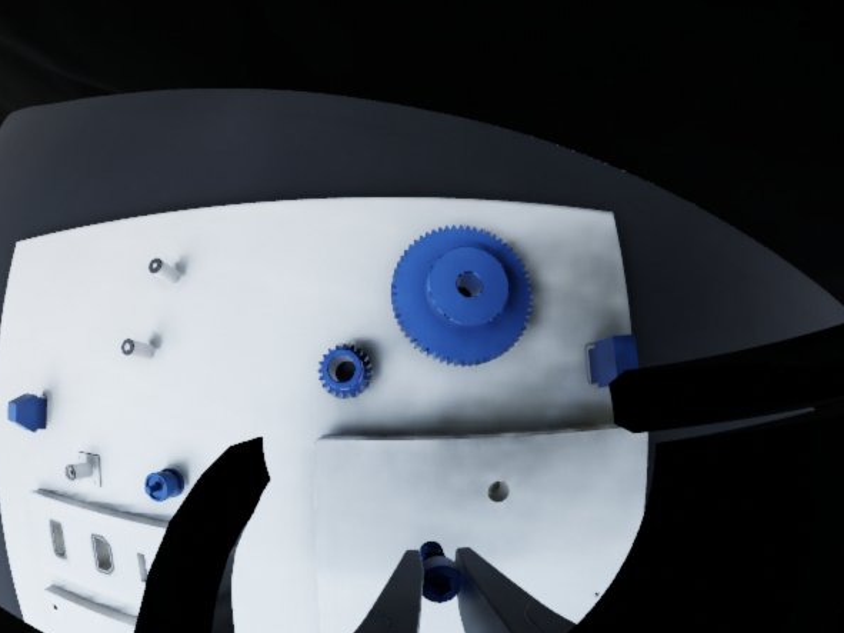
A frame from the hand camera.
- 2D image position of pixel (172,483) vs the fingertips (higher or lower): higher
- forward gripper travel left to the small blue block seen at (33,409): 48mm
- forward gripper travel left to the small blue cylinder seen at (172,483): 43mm
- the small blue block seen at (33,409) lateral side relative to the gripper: left
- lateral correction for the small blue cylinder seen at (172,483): left
